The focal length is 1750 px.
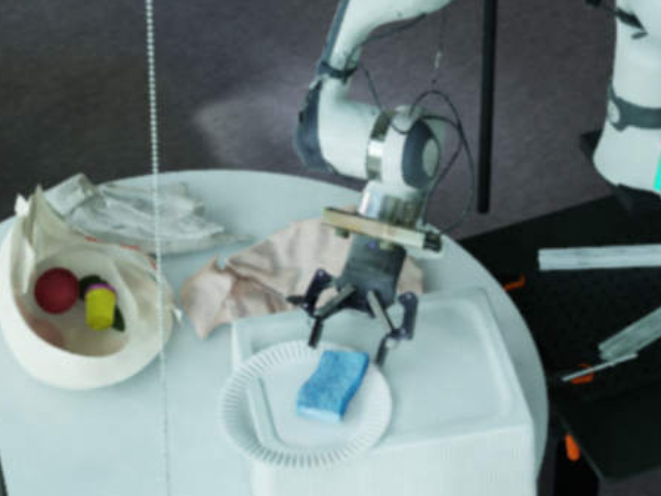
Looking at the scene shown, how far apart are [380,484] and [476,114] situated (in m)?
2.060

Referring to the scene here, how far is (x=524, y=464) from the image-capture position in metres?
2.280

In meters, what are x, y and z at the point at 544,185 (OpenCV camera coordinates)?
(0.487, -0.141, 3.997)

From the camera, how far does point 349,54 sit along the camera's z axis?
2226mm

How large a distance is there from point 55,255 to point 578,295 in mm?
831

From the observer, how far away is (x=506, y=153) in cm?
408.5

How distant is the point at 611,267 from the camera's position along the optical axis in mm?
2852

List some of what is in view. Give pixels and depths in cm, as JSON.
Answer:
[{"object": "yellow tub", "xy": [96, 310], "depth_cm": 257.4}, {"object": "white paper plate", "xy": [373, 397], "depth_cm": 227.3}, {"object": "blue sponge", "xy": [317, 394], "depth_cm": 226.0}]

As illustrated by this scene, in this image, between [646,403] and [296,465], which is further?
[646,403]

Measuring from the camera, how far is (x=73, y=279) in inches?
102.27

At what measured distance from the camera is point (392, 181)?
2252 millimetres

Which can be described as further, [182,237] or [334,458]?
[182,237]

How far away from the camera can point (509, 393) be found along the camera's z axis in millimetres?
2279

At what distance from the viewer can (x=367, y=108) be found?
2260 mm

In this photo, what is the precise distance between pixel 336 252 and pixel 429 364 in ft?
1.291

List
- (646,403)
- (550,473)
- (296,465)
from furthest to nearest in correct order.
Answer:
(550,473), (646,403), (296,465)

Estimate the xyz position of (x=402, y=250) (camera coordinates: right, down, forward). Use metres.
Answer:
(0.096, 0.004, 2.312)

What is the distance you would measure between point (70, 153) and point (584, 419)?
1852mm
